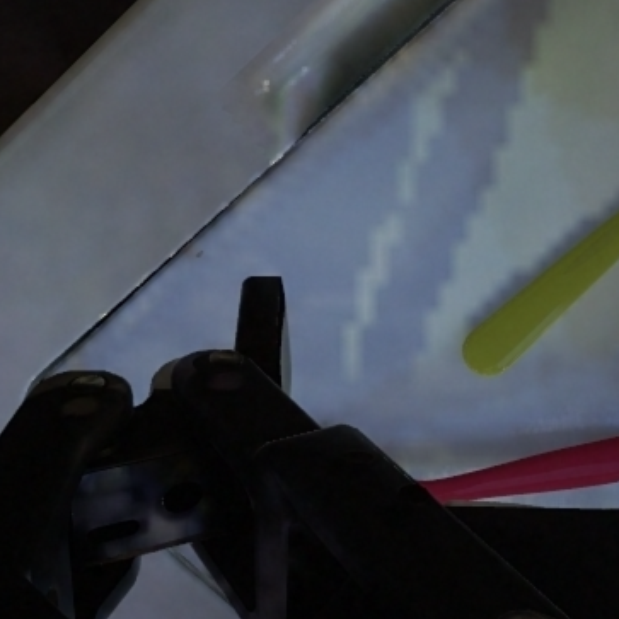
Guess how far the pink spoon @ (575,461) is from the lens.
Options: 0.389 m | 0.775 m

0.389 m

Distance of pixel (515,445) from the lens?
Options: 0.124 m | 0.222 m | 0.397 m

0.397 m

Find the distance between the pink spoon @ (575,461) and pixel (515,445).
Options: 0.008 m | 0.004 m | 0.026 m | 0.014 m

0.026 m

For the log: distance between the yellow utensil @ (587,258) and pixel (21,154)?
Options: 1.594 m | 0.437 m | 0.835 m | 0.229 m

0.229 m

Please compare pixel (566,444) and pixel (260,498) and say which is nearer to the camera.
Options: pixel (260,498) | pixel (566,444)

pixel (260,498)

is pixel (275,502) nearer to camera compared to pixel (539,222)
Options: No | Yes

Yes

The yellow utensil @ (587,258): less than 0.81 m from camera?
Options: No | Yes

Yes

